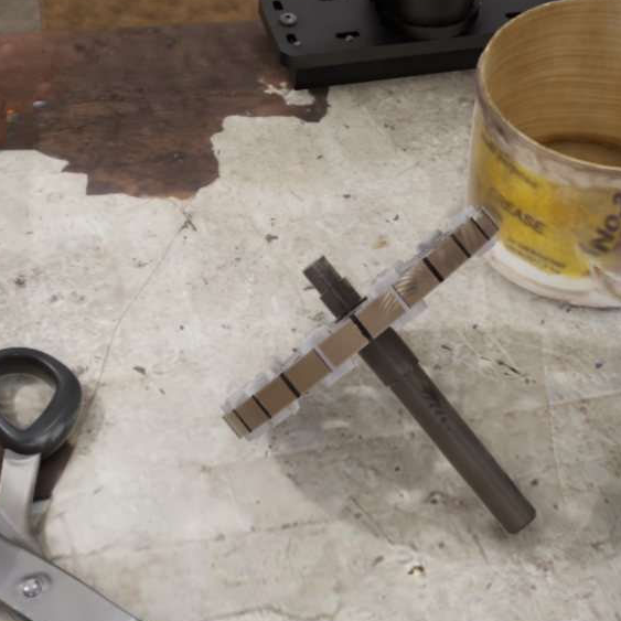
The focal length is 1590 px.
[request] Estimate the distance from the camera to the round tub at (589, 164). (Unit: meters)
[reply] Approximately 0.786 meters.
[request] Which one is more distant from the lens: point (233, 50) or the scissors at (46, 599)?
[reply] I'd go with point (233, 50).
[request] What depth does the camera see point (51, 60) at (meters)?
[reply] Roughly 0.986 meters from the viewpoint.
[request] What depth would a depth sensor at the camera report for the segmented disc at (419, 275) (meters)?
[reply] Roughly 0.674 meters.
[request] For this image, determine the depth of point (364, 374). (Unit: meters)
[reply] Roughly 0.818 meters from the viewpoint.
[request] Please tell me whether point (410, 249) or point (335, 503) is farther from the camera.
[reply] The more distant is point (410, 249).
[request] Work out whether point (100, 74) or point (95, 356) is the more distant one.
[reply] Point (100, 74) is more distant.
